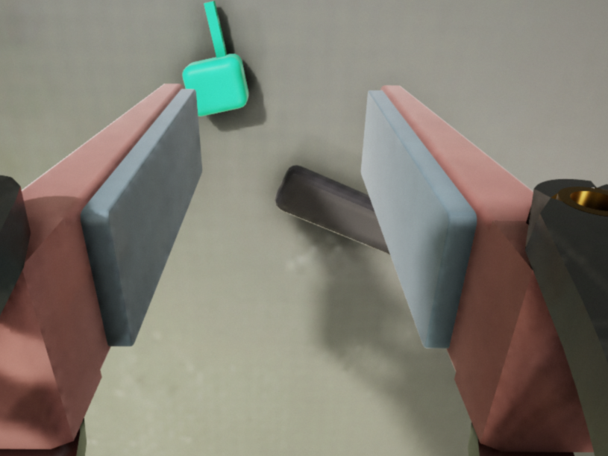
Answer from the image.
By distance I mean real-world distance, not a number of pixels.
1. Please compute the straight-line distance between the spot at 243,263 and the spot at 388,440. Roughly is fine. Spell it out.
Twelve centimetres.
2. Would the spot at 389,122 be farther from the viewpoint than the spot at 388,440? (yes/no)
No.
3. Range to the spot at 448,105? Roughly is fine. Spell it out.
Seventeen centimetres.
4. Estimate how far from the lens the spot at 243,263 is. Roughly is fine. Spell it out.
Nineteen centimetres.
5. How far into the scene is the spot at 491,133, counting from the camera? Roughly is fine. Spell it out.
Seventeen centimetres.
